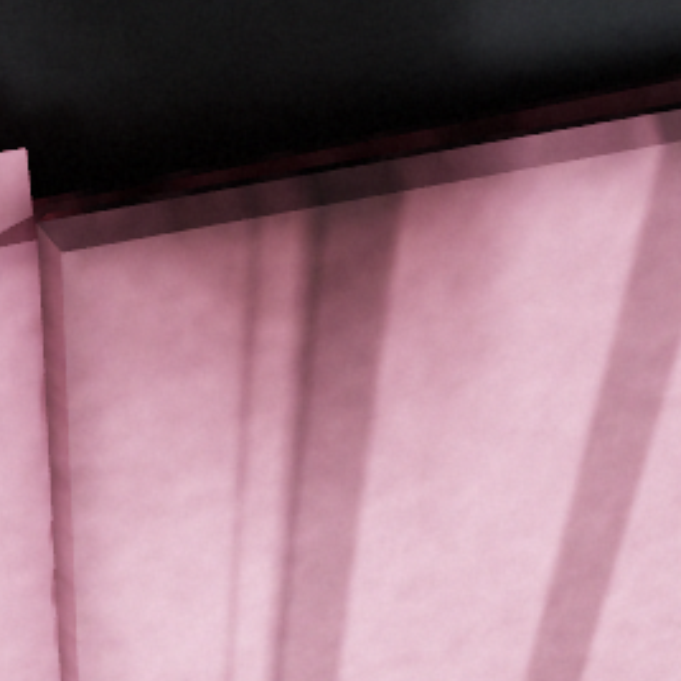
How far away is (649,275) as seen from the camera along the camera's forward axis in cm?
14.8

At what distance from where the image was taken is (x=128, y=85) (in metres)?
0.13

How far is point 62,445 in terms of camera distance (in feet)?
0.46

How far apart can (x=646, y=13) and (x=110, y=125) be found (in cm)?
4.1

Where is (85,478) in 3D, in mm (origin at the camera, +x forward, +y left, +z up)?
(143, 19, -11)

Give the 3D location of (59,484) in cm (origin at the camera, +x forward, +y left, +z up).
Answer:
(14.4, 2.1, -1.1)

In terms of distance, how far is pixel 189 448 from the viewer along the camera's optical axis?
0.14 metres

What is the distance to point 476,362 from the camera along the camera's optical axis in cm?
14.8

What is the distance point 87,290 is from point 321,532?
0.126ft

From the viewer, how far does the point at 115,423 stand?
139mm

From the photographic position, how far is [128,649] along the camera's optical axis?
0.16 meters

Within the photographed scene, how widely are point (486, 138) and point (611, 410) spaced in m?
0.03

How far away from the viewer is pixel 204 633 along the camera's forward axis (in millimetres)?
163

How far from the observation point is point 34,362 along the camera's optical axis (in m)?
0.14

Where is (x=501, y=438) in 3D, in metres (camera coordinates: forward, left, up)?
(0.157, -0.013, -0.008)

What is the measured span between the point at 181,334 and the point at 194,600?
33mm
